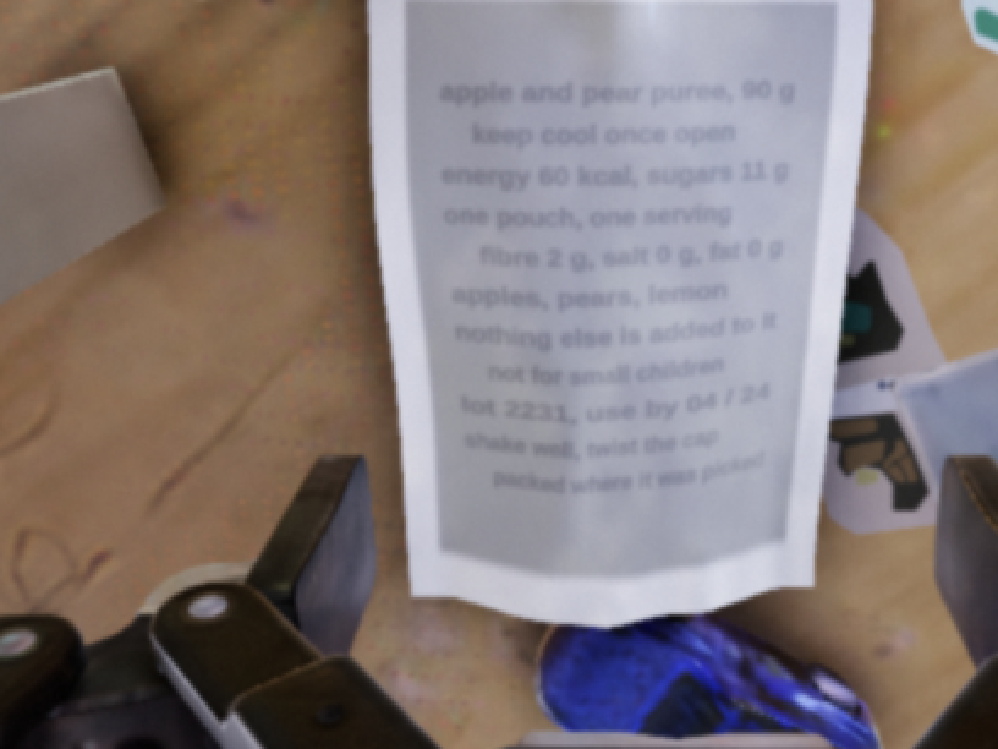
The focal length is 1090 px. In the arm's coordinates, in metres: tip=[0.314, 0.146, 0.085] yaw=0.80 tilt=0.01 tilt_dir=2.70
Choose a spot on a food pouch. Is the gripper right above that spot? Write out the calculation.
Food pouch: pixel (610, 94)
Going straight down, the gripper lands at: (649, 451)
Offset right in the picture: about -0.007 m
Offset up in the picture: about 0.059 m
Picture right, in the arm's axes = (cos(yaw), sin(yaw)) = (cos(0.80), sin(0.80)) = (0.697, 0.717)
Picture up, in the arm's axes = (-sin(yaw), cos(yaw)) = (-0.717, 0.697)
Move = offset right * picture right + offset up * picture up = -0.007 * (0.697, 0.717) + 0.059 * (-0.717, 0.697) = (-0.047, 0.036) m
Goal = tip + move = (0.314, 0.146) + (-0.047, 0.036) = (0.267, 0.182) m
Distance to move = sqrt((-0.047)^2 + 0.036^2) = 0.059 m
Lined up (within 0.02 m)? 0.059 >= 0.02, so no
